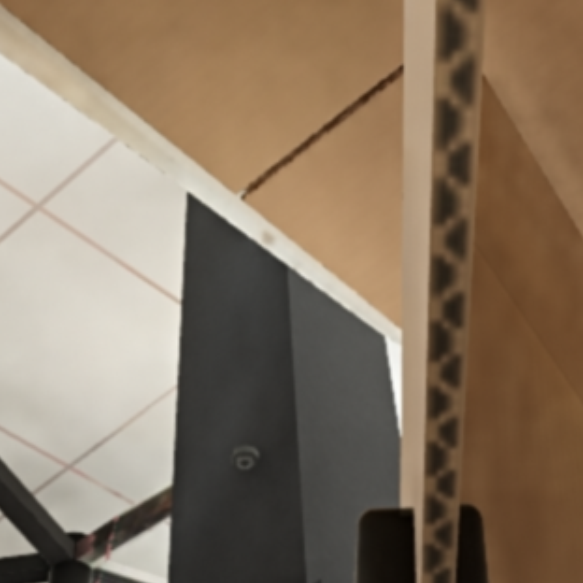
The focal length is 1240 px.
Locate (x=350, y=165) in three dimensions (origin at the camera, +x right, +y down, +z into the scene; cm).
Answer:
(2.6, -5.5, 53.6)

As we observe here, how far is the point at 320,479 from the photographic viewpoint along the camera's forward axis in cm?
92.0

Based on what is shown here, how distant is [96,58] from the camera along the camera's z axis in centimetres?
49.7

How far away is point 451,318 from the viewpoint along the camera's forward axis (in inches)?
3.51

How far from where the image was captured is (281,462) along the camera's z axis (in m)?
0.927

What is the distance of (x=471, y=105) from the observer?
0.250 ft

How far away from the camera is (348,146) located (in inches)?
20.85

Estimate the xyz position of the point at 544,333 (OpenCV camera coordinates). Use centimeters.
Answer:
(9.0, 1.5, 44.0)

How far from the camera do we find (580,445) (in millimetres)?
430

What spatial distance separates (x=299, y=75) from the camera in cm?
50.6

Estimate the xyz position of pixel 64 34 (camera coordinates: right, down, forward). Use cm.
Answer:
(-9.0, -10.2, 48.9)

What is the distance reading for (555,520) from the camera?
376mm
